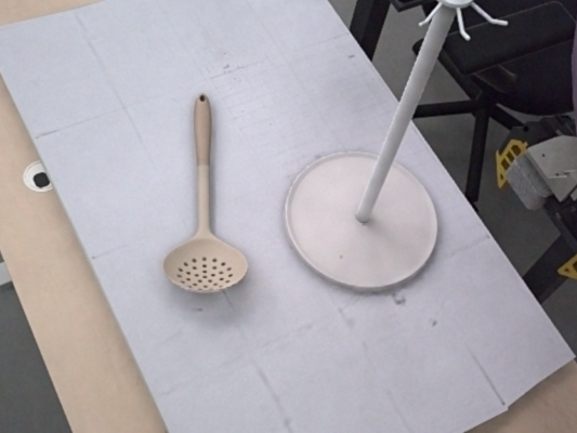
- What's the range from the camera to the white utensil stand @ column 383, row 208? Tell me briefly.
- 1.078 m.
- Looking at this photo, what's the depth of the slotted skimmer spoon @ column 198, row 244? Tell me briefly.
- About 1.024 m.
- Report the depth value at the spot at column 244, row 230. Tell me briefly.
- It's 1.051 m away.
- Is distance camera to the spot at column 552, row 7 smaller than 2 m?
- Yep.
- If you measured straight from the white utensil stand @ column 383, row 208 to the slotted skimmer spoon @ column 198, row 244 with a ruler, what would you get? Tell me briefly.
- Straight line: 0.256 m.
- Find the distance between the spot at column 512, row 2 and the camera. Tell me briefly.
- It's about 1.659 m away.
